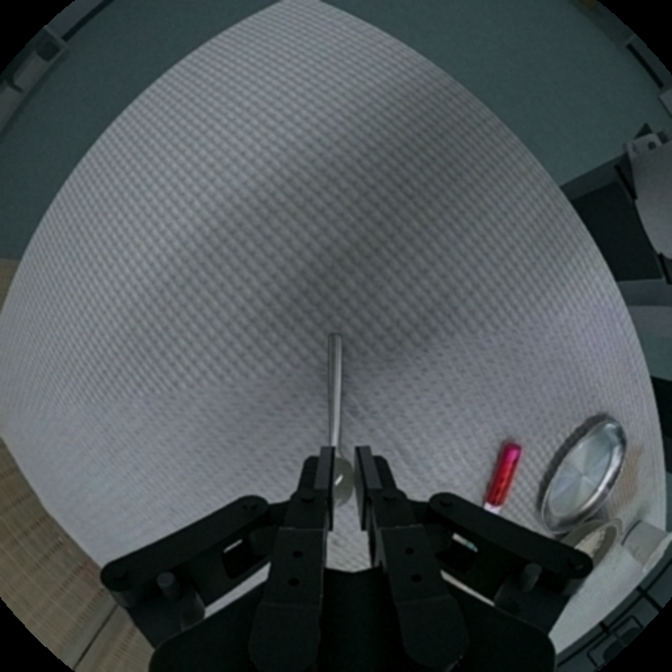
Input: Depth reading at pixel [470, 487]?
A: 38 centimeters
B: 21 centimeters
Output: B: 21 centimeters
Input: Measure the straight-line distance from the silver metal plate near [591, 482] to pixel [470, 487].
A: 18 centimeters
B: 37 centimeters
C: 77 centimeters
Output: A: 18 centimeters
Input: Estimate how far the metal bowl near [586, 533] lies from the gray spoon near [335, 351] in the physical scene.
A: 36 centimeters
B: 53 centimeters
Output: A: 36 centimeters
